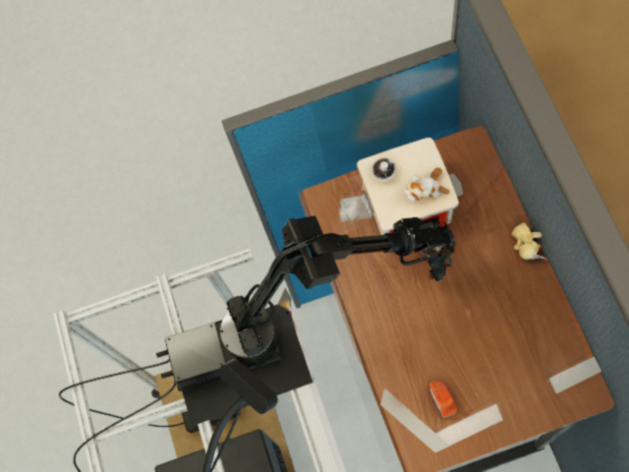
If you stretched a string from the white stuffed toy near column 423, row 188 straight to the surface at column 499, row 436, how long would it be, in feet?
1.5 feet
I need to know if the surface at column 499, row 436 is closer than 3 feet to the camera. Reply YES or NO.
NO
When you look at this picture and think about how far things are from the camera, which would you say is nearer, the surface at column 489, row 431 or the surface at column 230, row 421?
The surface at column 489, row 431
please estimate depth for the surface at column 567, row 62
Use feet.
6.1 feet
How far does the camera sit from the yellow stuffed toy near column 531, row 248, in feet?
5.3 feet
